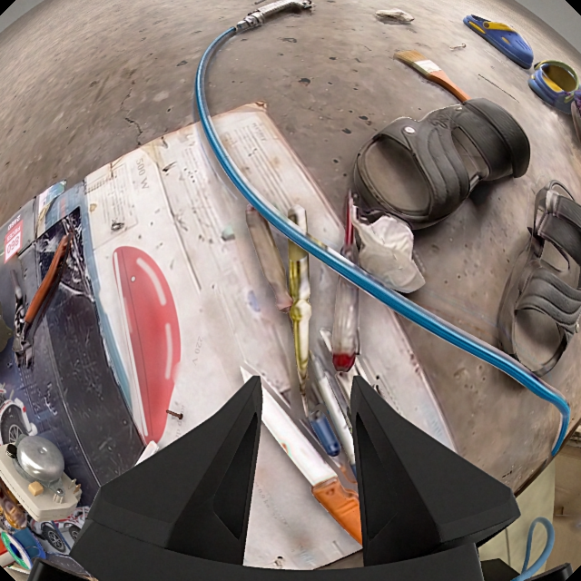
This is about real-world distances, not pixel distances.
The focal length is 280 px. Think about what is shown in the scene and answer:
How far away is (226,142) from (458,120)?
0.671 ft

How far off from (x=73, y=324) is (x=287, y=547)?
243 millimetres

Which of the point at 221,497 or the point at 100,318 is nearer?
the point at 221,497

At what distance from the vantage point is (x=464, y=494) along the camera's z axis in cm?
3.4

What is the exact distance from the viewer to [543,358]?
16.7cm

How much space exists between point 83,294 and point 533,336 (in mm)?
380

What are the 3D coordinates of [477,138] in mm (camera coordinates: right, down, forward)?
(146, -119, 158)

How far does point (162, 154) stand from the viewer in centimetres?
21.5

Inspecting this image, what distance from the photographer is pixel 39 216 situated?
19.9 centimetres

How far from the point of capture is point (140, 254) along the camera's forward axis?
0.630 feet

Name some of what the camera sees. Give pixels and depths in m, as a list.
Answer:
- blue hose (222,156): 0.198 m
- crumpled white tissue (394,254): 0.170 m
- screwdriver (276,267): 0.177 m
- kitchen knife (313,468): 0.155 m
- dark grey sandal (488,136): 0.153 m

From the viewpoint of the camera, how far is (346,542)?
0.145 metres

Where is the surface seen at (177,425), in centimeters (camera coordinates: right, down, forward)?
(-7.8, 9.4, 16.5)

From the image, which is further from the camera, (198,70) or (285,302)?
(198,70)

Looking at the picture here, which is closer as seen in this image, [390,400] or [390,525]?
[390,525]

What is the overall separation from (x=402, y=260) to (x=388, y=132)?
0.117 metres

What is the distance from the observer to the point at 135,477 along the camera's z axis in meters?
0.041

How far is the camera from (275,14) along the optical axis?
284 mm
